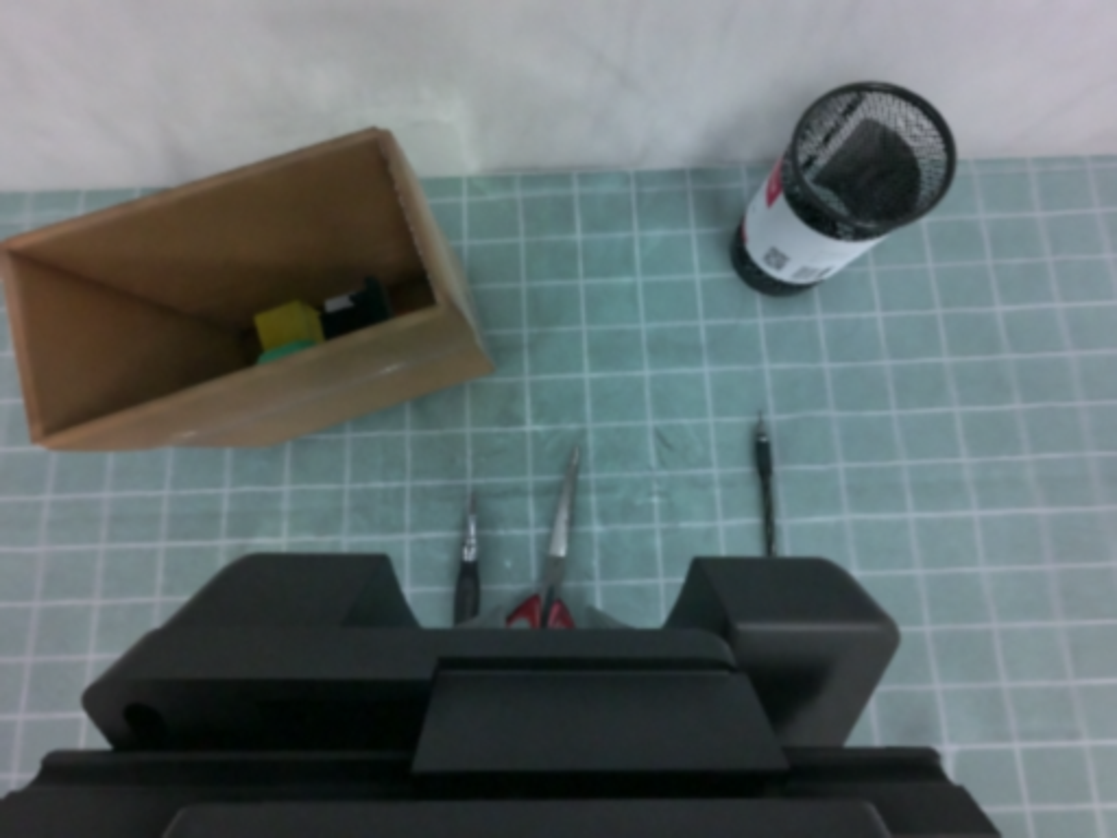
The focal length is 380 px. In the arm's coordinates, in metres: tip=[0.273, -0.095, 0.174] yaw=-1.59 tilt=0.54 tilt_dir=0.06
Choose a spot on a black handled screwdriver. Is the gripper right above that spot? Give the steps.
Black handled screwdriver: at (465, 575)
Going straight down, the gripper lands at: (554, 545)
Gap right in the picture: about -0.062 m
Gap up in the picture: about -0.018 m
Picture right, in the arm's axes = (cos(yaw), sin(yaw)) = (cos(-1.59), sin(-1.59)) = (-0.019, -1.000)
Picture up, in the arm's axes = (-sin(yaw), cos(yaw)) = (1.000, -0.019)
Move = gap right * picture right + gap up * picture up = -0.062 * (-0.019, -1.000) + (-0.018) * (1.000, -0.019) = (-0.017, 0.062) m
New position = tip + move = (0.273, -0.095) + (-0.017, 0.062) = (0.256, -0.033) m
Distance to move = sqrt((-0.017)^2 + 0.062^2) = 0.064 m
Lined up (within 0.02 m)? 0.064 >= 0.02, so no
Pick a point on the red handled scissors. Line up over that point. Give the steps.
Red handled scissors: at (533, 609)
Going straight down, the gripper lands at: (554, 545)
Gap right in the picture: about -0.014 m
Gap up in the picture: about -0.043 m
Picture right, in the arm's axes = (cos(yaw), sin(yaw)) = (cos(-1.59), sin(-1.59)) = (-0.019, -1.000)
Picture up, in the arm's axes = (-sin(yaw), cos(yaw)) = (1.000, -0.019)
Move = gap right * picture right + gap up * picture up = -0.014 * (-0.019, -1.000) + (-0.043) * (1.000, -0.019) = (-0.043, 0.015) m
New position = tip + move = (0.273, -0.095) + (-0.043, 0.015) = (0.230, -0.080) m
Distance to move = sqrt((-0.043)^2 + 0.015^2) = 0.046 m
Lined up before moving (within 0.02 m)? 0.046 >= 0.02, so no
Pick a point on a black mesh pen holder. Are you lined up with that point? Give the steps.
Black mesh pen holder: at (803, 254)
Going straight down, the gripper lands at: (554, 545)
Gap right in the picture: about 0.159 m
Gap up in the picture: about 0.196 m
Picture right, in the arm's axes = (cos(yaw), sin(yaw)) = (cos(-1.59), sin(-1.59)) = (-0.019, -1.000)
Picture up, in the arm's axes = (-sin(yaw), cos(yaw)) = (1.000, -0.019)
Move = gap right * picture right + gap up * picture up = 0.159 * (-0.019, -1.000) + 0.196 * (1.000, -0.019) = (0.193, -0.163) m
New position = tip + move = (0.273, -0.095) + (0.193, -0.163) = (0.466, -0.258) m
Distance to move = sqrt(0.193^2 + (-0.163)^2) = 0.253 m
Lined up (within 0.02 m)? 0.253 >= 0.02, so no
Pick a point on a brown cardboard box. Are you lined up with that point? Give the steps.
Brown cardboard box: at (121, 306)
Going straight down, the gripper lands at: (554, 545)
Gap right in the picture: about -0.250 m
Gap up in the picture: about 0.144 m
Picture right, in the arm's axes = (cos(yaw), sin(yaw)) = (cos(-1.59), sin(-1.59)) = (-0.019, -1.000)
Picture up, in the arm's axes = (-sin(yaw), cos(yaw)) = (1.000, -0.019)
Move = gap right * picture right + gap up * picture up = -0.250 * (-0.019, -1.000) + 0.144 * (1.000, -0.019) = (0.149, 0.247) m
New position = tip + move = (0.273, -0.095) + (0.149, 0.247) = (0.422, 0.152) m
Distance to move = sqrt(0.149^2 + 0.247^2) = 0.288 m
Lined up (within 0.02 m)? 0.288 >= 0.02, so no
